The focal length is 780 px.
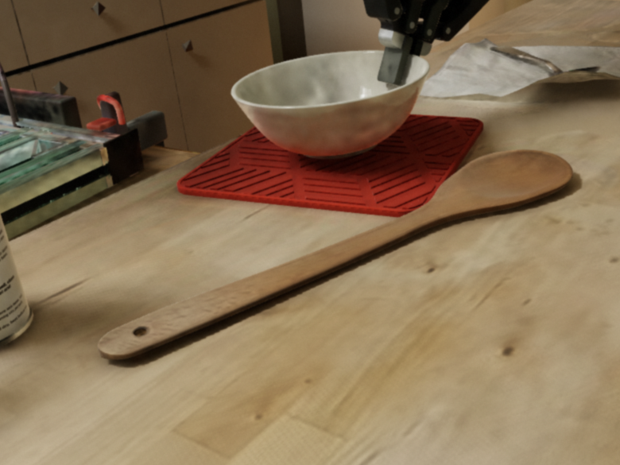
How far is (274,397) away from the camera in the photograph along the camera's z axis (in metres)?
0.34

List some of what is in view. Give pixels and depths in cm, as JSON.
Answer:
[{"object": "white bowl", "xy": [351, 118], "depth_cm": 50.9}, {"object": "wooden spoon", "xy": [532, 170], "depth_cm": 52.3}]

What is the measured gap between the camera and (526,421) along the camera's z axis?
1.012 feet

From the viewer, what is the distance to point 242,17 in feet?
7.96

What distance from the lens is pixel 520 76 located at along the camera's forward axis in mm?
734

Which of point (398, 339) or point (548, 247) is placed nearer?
point (398, 339)

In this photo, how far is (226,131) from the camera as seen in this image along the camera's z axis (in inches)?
97.33

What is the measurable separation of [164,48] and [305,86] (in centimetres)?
168.3

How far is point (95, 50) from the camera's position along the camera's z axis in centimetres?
204.7

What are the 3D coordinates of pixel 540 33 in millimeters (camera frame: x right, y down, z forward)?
(271, -234, 896)

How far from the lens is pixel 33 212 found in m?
0.65

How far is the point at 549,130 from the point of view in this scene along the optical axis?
0.60 m

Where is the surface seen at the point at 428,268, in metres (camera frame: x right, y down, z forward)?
(0.066, 0.020, 0.428)

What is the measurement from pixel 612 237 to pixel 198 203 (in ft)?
0.89

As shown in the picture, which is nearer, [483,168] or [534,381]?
[534,381]

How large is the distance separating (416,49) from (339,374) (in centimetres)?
31.8

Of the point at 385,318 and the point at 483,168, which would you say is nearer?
the point at 385,318

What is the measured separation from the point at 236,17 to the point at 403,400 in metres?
2.21
